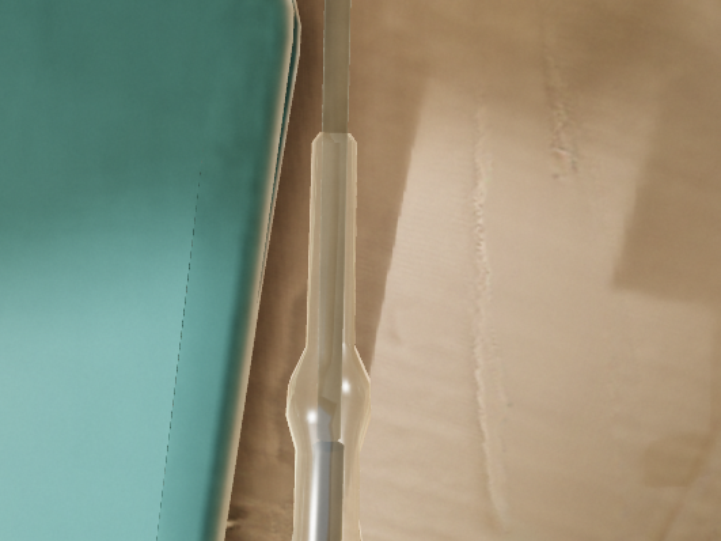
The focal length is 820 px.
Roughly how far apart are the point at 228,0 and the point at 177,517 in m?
0.079

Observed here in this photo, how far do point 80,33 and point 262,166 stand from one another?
3.0cm

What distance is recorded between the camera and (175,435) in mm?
127

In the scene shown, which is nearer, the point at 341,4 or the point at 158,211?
the point at 341,4

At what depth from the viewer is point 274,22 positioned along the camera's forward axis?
11.4 cm

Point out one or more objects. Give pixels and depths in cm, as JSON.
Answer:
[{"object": "clear screwdriver", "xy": [321, 502], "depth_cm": 8.5}]

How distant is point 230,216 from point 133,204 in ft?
0.045

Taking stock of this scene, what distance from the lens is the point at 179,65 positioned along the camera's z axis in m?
0.112

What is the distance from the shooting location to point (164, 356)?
0.402 ft

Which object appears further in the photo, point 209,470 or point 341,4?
point 209,470

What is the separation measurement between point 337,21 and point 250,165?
4.2 cm

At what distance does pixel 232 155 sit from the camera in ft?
0.381

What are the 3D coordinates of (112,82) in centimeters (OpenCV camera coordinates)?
(-3.4, -2.6, 11.3)

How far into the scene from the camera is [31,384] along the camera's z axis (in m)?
0.124

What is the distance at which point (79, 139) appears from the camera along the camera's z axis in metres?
0.115

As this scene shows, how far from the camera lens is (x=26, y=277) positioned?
4.72 inches

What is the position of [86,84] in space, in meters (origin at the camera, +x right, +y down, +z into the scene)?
(-0.038, -0.025, 0.113)

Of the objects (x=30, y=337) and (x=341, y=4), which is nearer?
(x=341, y=4)
